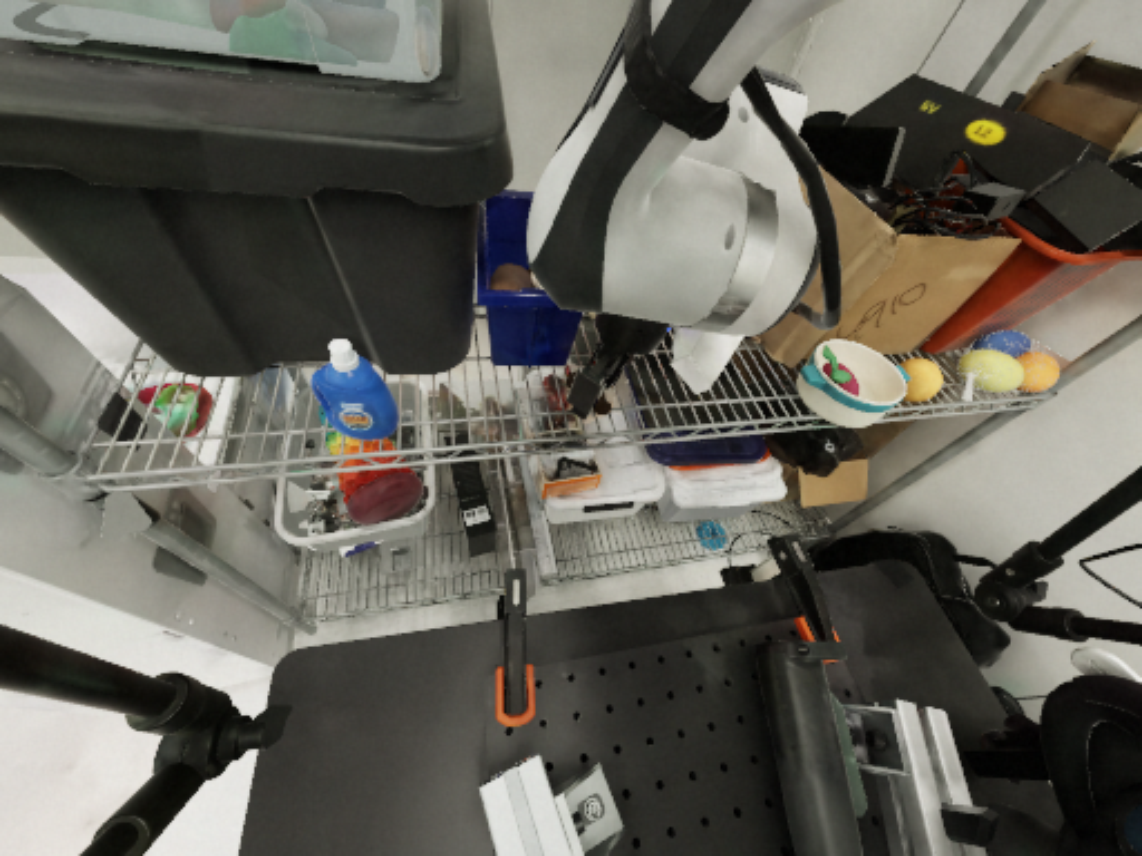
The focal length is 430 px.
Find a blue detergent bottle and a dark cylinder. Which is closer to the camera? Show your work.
Blue detergent bottle: at (362, 391), depth ≈ 43.0 cm
Dark cylinder: at (804, 765), depth ≈ 29.7 cm
Compare the depths: 29.7 < 43.0
Closer to the camera: dark cylinder
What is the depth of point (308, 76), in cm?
34.9
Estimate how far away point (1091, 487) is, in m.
0.743
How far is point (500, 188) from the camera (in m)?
0.365
